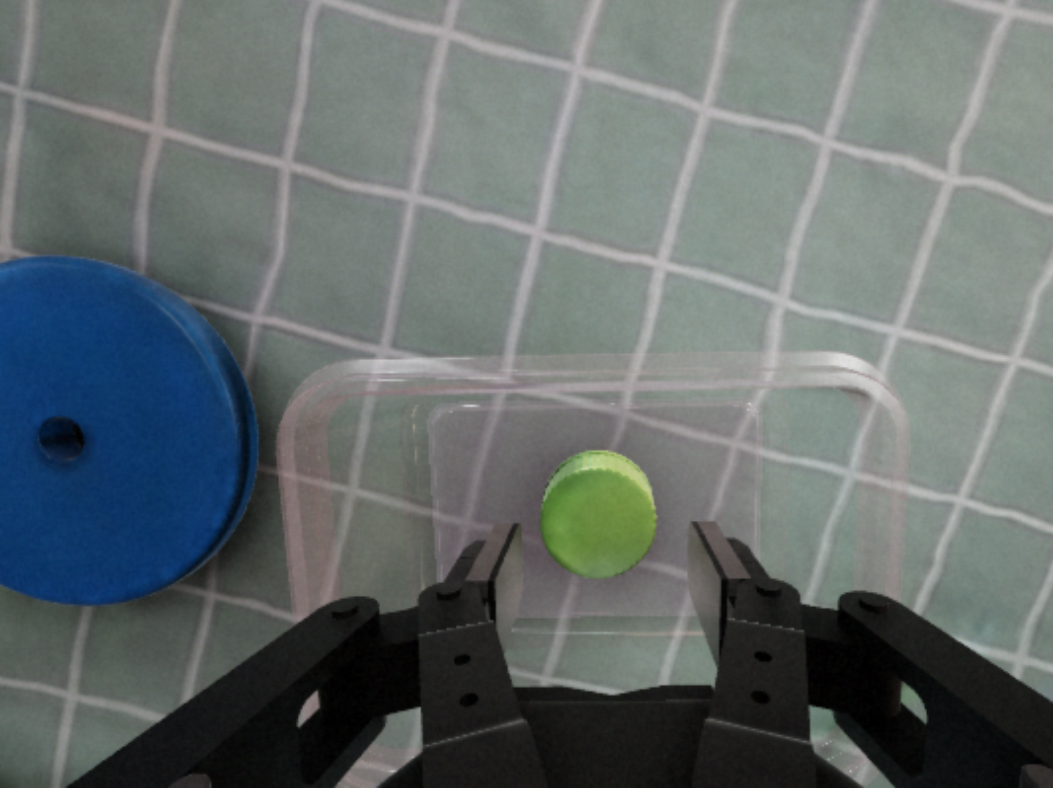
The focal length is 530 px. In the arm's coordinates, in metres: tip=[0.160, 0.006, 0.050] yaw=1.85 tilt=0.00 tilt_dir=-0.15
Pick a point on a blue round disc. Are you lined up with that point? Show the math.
Blue round disc: pixel (56, 506)
Spot straight below the gripper: (605, 551)
Error right in the picture ≈ -0.167 m
Error up in the picture ≈ 0.012 m
Picture right, in the arm's axes = (cos(yaw), sin(yaw)) = (cos(1.85), sin(1.85)) = (-0.276, 0.961)
Picture up, in the arm's axes = (-sin(yaw), cos(yaw)) = (-0.961, -0.276)
Move = error right * picture right + error up * picture up = -0.167 * (-0.276, 0.961) + 0.012 * (-0.961, -0.276) = (0.035, -0.164) m
New position = tip + move = (0.160, 0.006) + (0.035, -0.164) = (0.195, -0.158) m
Length of the move = sqrt(0.035^2 + (-0.164)^2) = 0.168 m
Lined up (within 0.02 m)? 0.168 >= 0.02, so no
